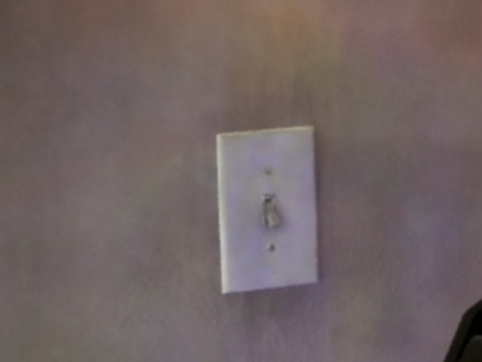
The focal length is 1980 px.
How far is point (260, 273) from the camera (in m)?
1.55
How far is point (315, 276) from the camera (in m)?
1.56
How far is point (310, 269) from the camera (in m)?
1.56
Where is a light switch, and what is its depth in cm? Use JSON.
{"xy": [282, 160], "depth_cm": 153.7}
